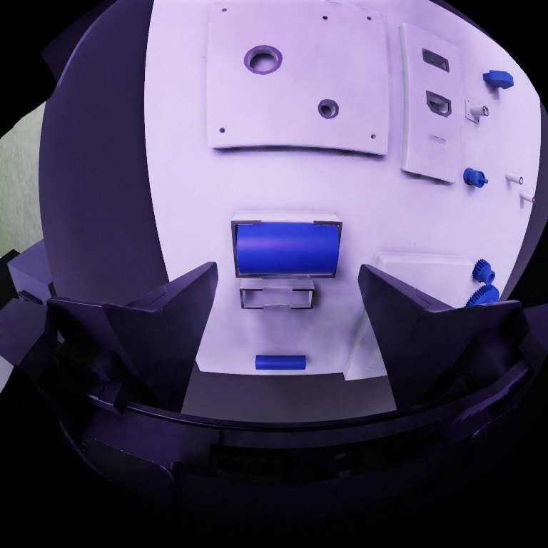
distance camera the blue rod near (x=269, y=361) Approx. 20.3 centimeters.
Compared to 4.6 centimeters, is the thick blue cylinder near (x=318, y=248) wider? No.
What distance is the small blue stepped cylinder near (x=469, y=173) from the camera at? Approx. 11.2 centimeters.
In the real world, how long is the thick blue cylinder near (x=318, y=248)? Approx. 5.7 centimeters.
Camera-to-thick blue cylinder near (x=318, y=248) range? Approx. 12.1 centimeters.
